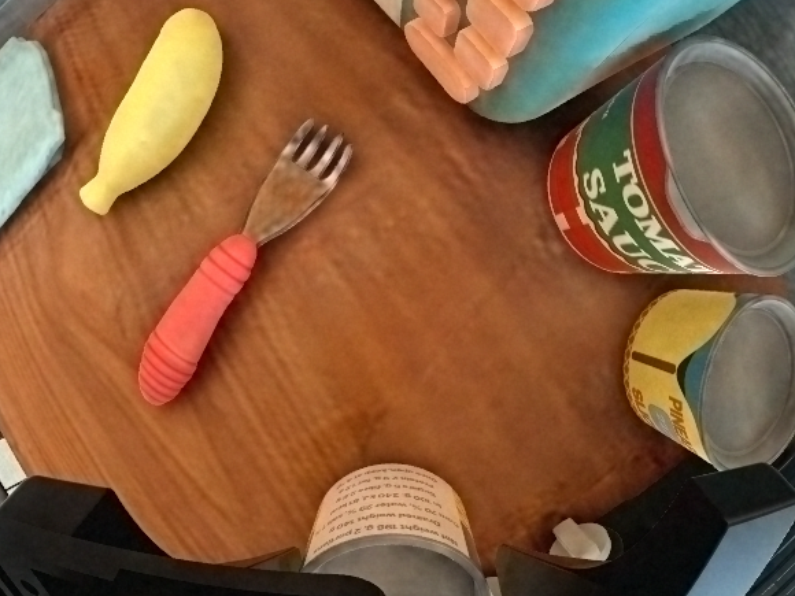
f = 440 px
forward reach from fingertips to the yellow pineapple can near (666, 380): 1 cm.
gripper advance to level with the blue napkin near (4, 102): 7 cm.
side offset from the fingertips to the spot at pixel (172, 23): Left by 9 cm.
